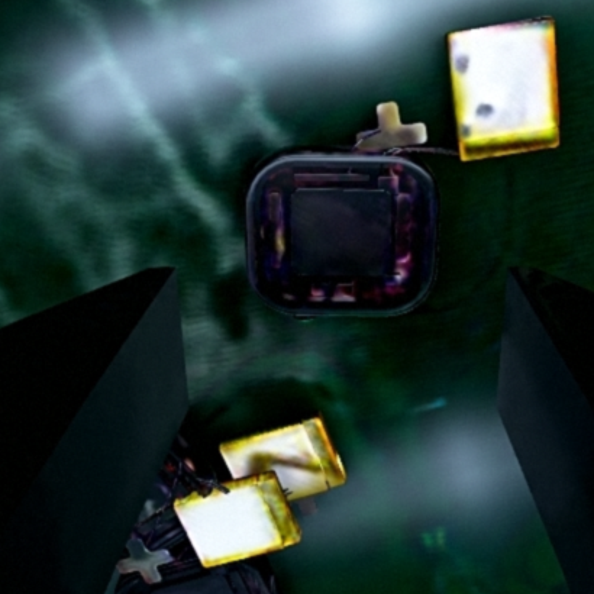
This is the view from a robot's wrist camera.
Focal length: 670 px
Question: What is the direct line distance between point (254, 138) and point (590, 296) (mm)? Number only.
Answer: 91

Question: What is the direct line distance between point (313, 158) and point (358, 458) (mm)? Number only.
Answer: 91

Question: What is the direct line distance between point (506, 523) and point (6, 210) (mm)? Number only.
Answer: 165

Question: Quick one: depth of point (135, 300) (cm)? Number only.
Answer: 10.1

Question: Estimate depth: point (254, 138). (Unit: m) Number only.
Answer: 0.159

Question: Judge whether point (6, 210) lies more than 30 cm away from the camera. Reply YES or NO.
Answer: NO.

